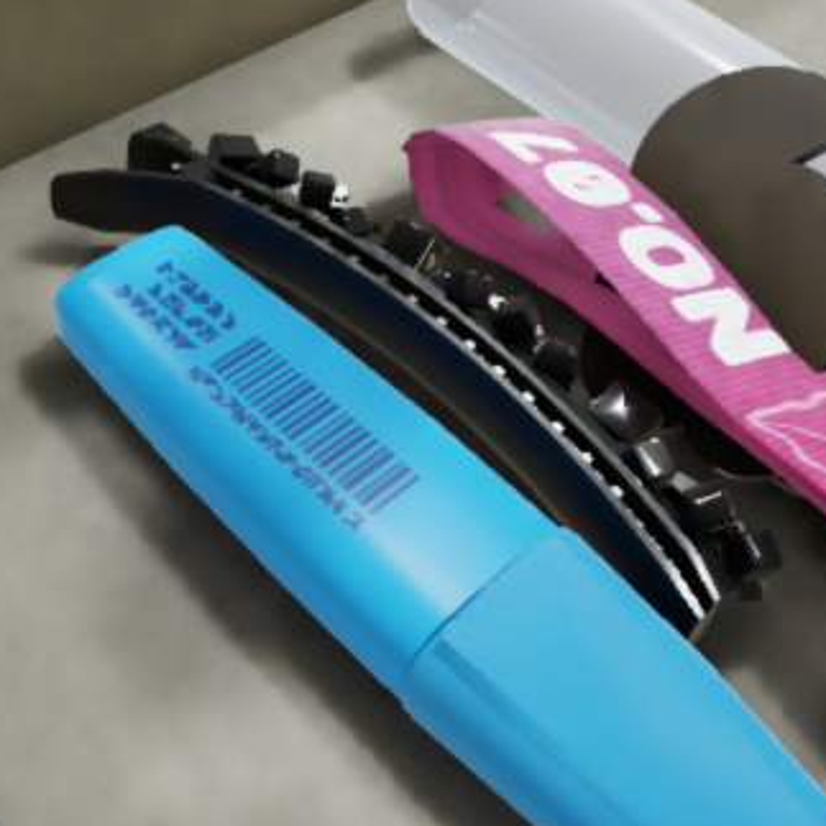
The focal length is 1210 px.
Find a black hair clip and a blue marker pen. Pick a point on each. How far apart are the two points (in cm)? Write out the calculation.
Black hair clip: pixel (413, 300), depth ≈ 15.0 cm
Blue marker pen: pixel (364, 530), depth ≈ 12.4 cm
Offset in the image plane ≈ 2.4 cm
Depth offset = 15.0 - 12.4 = 2.6 cm
Straight-line distance = sqrt(offset in the image plane^2 + depth offset^2) = sqrt(2.4^2 + 2.6^2) = 3.5 cm
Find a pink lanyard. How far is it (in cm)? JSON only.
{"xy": [742, 244], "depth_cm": 14.9}
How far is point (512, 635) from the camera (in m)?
0.116
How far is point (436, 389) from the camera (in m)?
0.150
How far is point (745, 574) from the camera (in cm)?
12.7
